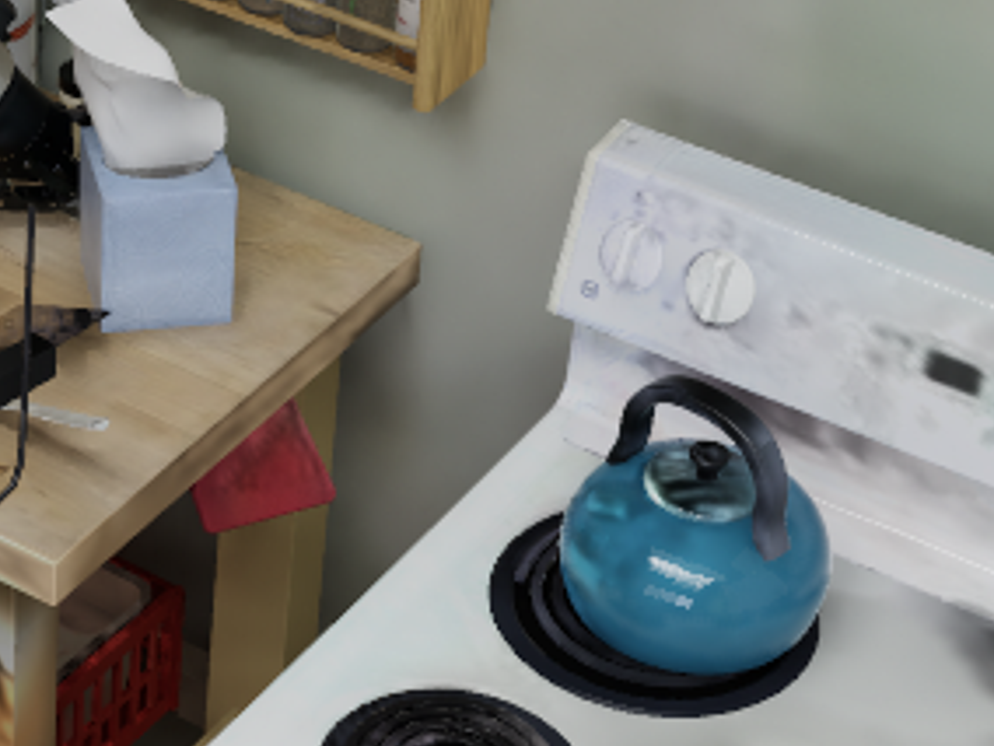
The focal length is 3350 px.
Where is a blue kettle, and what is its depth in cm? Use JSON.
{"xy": [701, 572], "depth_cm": 237.6}
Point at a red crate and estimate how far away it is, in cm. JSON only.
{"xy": [127, 712], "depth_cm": 317.8}
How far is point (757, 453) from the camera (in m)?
2.355
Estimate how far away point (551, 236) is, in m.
2.806
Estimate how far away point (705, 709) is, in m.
2.401
